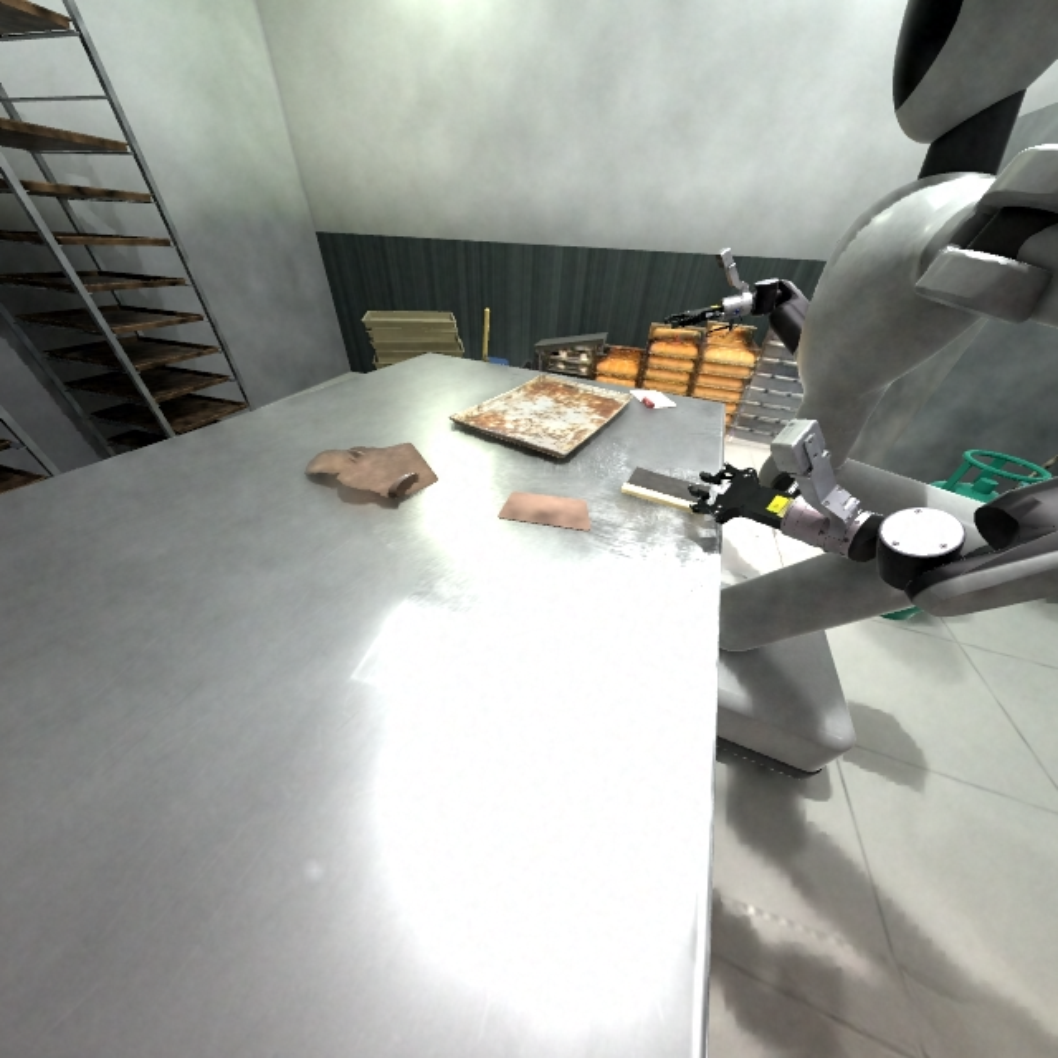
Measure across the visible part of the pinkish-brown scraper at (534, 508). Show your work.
True span ≈ 14.5 cm
Opposite edges: (505, 504), (588, 516)
Span in pixels = √((588 - 505)² + (516 - 504)²) = 84 px
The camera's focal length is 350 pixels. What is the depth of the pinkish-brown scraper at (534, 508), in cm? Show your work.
Distance from the camera = focal length × true span / span in pixels = 350 × 14.5 / 84 = 60.4 cm
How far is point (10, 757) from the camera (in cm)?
30.2
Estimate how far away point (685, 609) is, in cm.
45.9
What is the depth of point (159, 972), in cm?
21.9
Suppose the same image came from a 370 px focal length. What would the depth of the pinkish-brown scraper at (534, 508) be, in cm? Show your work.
Distance from the camera = focal length × true span / span in pixels = 370 × 14.5 / 84 = 63.9 cm
